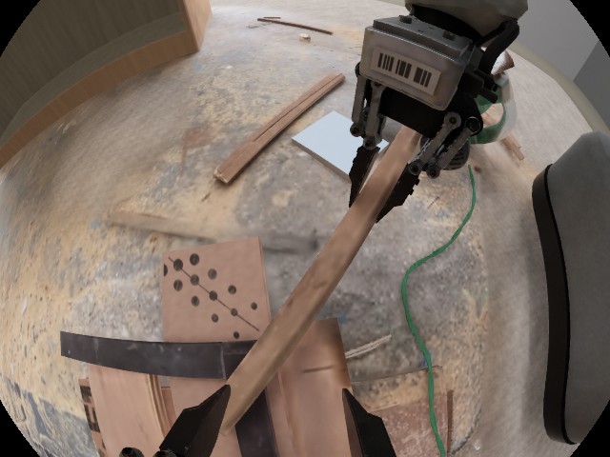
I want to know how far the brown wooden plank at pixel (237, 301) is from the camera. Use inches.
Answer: 8.7 inches
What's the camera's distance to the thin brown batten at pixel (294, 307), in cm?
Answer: 17.1 centimeters
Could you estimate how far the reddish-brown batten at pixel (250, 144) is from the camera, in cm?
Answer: 41.4 centimeters
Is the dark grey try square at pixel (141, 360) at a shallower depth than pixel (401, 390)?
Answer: yes
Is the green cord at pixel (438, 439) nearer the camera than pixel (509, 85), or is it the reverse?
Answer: the green cord at pixel (438, 439)
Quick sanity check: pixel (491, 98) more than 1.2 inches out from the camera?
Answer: yes
